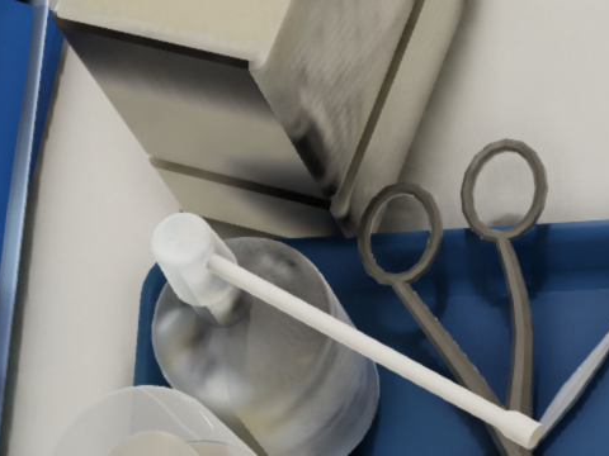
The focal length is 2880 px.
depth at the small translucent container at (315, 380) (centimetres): 63.8
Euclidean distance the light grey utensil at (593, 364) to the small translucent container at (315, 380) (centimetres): 7.0
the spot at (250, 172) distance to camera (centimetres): 67.5
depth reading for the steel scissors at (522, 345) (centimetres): 66.4
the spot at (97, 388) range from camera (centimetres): 70.3
